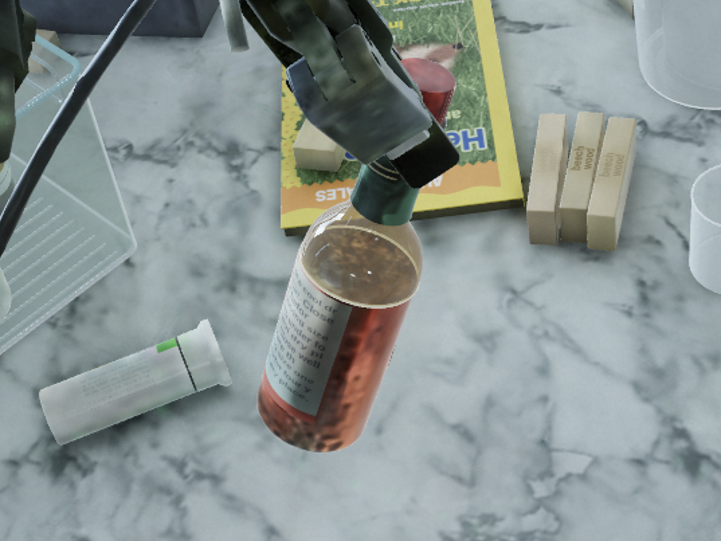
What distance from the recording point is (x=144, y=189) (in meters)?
0.811

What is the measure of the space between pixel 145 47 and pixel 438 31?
7.44 inches

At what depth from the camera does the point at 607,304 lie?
70.7 cm

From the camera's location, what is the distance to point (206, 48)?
894mm

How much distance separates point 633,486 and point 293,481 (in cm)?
15.4

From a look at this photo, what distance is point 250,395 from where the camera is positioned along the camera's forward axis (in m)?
0.698

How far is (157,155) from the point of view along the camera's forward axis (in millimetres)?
830

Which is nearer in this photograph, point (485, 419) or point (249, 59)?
point (485, 419)

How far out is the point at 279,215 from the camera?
782 mm

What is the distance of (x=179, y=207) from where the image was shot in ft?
2.615

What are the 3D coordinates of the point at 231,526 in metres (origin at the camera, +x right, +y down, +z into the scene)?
(-0.059, 0.116, 0.647)

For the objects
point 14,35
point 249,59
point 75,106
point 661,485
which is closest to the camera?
point 75,106

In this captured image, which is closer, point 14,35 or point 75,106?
point 75,106

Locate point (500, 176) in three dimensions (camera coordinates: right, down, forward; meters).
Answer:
(0.075, -0.051, 0.767)

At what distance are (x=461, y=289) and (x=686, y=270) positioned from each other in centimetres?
11.4

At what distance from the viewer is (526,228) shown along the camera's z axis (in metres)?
0.750

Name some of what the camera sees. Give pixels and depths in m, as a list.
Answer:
- red sauce bottle (372,240): 0.541 m
- white tube (145,392): 0.679 m
- wooden block (610,200): 0.720 m

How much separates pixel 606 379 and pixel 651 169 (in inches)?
5.74
